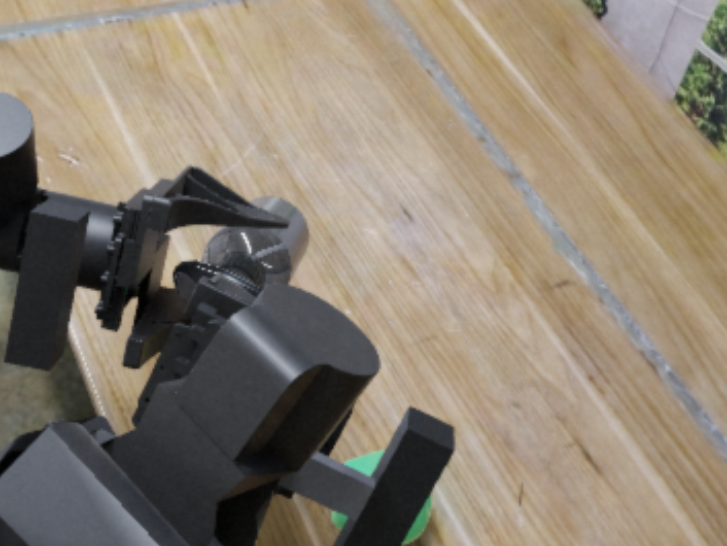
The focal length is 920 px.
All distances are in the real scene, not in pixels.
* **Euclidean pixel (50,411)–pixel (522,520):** 1149 millimetres
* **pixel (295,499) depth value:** 733 millimetres
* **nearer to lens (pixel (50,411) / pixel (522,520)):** pixel (522,520)
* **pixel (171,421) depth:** 355 millimetres
